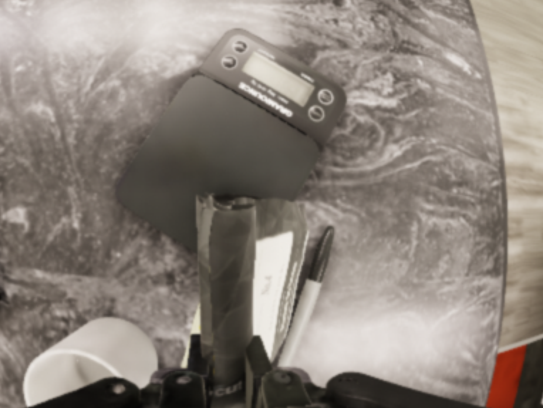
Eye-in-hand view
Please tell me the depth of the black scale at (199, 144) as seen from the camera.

268 millimetres.

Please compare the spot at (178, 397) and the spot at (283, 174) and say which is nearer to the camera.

The spot at (178, 397).

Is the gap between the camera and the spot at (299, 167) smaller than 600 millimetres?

Yes.

